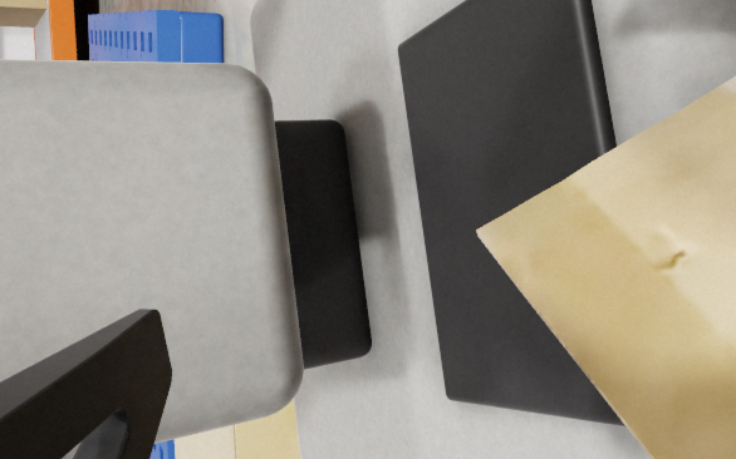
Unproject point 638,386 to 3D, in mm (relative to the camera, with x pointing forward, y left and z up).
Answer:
(181, -66, -38)

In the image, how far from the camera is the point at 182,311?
0.336 meters

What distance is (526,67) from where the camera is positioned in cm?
32.1

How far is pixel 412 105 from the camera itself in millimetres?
412

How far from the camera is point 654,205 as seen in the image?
0.690 ft

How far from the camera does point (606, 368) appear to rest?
7.35 inches

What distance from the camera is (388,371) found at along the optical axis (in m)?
0.484

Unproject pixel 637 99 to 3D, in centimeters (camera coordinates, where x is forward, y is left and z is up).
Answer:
(28.0, -10.3, 5.0)

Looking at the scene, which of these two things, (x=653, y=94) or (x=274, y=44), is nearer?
(x=653, y=94)

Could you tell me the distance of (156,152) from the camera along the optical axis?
1.107 feet

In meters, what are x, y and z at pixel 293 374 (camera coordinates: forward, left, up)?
(0.357, 0.033, -0.065)

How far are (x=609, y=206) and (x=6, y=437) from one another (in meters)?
0.172

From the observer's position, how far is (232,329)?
344 mm

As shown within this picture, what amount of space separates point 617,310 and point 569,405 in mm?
138

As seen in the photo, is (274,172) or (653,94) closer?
(653,94)

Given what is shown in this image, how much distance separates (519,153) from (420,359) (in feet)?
0.531

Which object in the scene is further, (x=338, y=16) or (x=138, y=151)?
(x=338, y=16)

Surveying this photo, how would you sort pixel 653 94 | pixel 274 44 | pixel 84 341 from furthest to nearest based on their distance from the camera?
pixel 274 44 > pixel 653 94 > pixel 84 341

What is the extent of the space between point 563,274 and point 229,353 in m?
0.181

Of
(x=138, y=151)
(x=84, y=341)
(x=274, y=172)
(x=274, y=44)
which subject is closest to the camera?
(x=84, y=341)

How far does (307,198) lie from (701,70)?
0.907 feet

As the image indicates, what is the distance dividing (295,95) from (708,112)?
1.299 feet

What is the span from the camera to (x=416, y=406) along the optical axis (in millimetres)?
456
